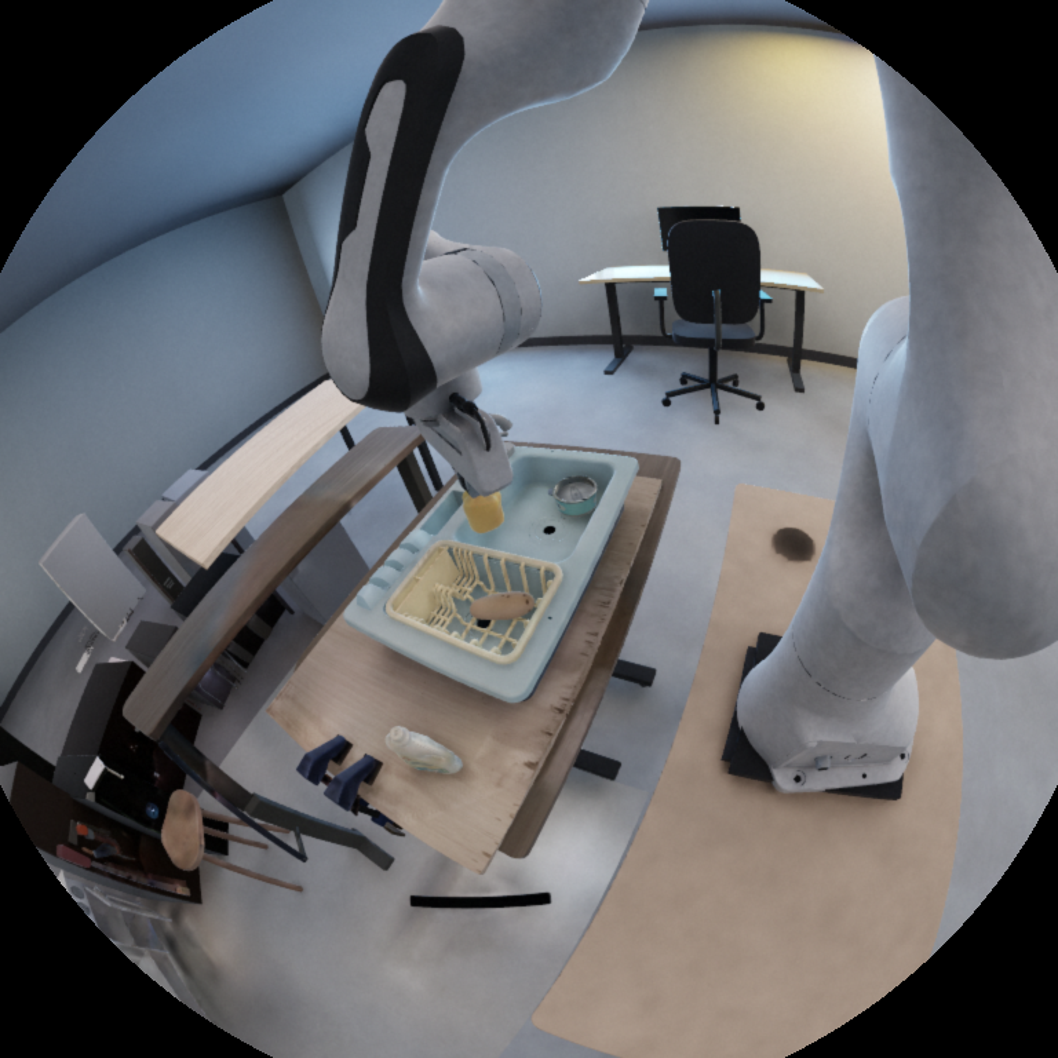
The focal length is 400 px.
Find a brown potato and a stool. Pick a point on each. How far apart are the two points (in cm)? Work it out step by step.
Brown potato: at (492, 606), depth ≈ 45.0 cm
Stool: at (189, 823), depth ≈ 53.2 cm
Offset in the image plane ≈ 98.3 cm
Depth offset = 53.2 − 45.0 = 8.2 cm
Distance = √(offset in the image plane² + depth offset²) = √(98.3² + 8.2²) = 98.6 cm
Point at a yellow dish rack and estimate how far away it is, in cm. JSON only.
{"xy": [437, 582], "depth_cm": 49.2}
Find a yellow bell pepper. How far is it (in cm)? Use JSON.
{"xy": [484, 509], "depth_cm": 47.9}
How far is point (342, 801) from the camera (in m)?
0.321
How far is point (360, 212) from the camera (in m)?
0.155
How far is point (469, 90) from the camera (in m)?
0.105
